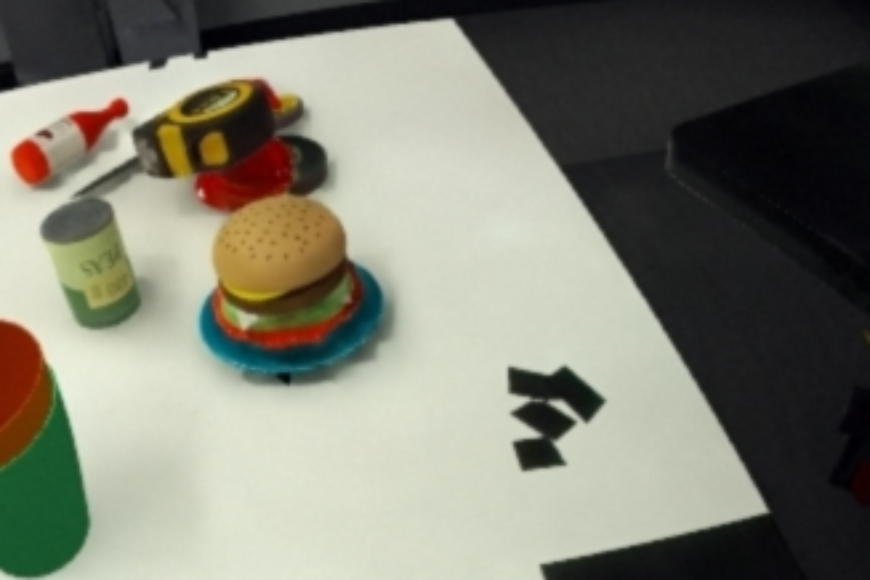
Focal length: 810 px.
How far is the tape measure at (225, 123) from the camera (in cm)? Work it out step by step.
True size: about 9.4 cm
Endpoints: (143, 164), (271, 101)
Size in the image = sqrt((271 - 143)^2 + (164 - 101)^2) = 143 px
Depth = focal length * true size / size in the image = 810 * 9.4 / 143 = 53.2 cm
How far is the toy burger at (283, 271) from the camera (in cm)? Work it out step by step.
True size: about 7.5 cm
Endpoints: (271, 197), (296, 345)
Size in the image = sqrt((296 - 271)^2 + (345 - 197)^2) = 150 px
Depth = focal length * true size / size in the image = 810 * 7.5 / 150 = 40.5 cm
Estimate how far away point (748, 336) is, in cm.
146.7
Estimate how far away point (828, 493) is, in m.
1.162
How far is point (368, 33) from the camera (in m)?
0.768
